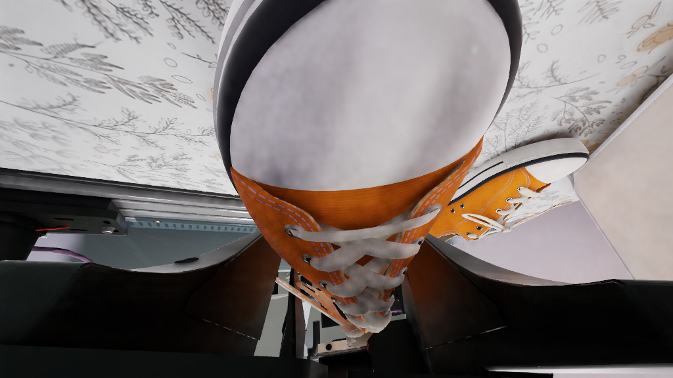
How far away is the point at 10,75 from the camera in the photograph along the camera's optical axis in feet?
0.433

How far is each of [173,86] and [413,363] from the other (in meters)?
0.270

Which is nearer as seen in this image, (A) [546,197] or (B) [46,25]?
(B) [46,25]

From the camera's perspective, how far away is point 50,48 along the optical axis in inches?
4.80

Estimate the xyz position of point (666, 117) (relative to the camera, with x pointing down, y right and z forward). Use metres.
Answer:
(-0.055, 0.257, 0.170)

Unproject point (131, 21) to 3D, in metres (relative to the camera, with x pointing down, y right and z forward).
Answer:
(-0.088, -0.107, 0.115)

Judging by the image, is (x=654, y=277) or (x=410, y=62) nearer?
(x=410, y=62)

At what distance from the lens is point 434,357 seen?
0.100 meters

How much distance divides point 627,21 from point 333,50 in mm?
235

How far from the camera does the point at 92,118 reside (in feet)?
0.540

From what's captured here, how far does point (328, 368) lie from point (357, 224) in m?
0.191

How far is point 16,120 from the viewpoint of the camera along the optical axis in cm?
15.9

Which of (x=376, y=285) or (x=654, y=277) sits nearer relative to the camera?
(x=376, y=285)

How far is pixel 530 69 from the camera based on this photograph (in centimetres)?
16.4

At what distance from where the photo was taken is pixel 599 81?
181 mm

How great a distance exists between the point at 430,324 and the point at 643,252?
0.976 feet

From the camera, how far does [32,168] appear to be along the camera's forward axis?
20.7 cm
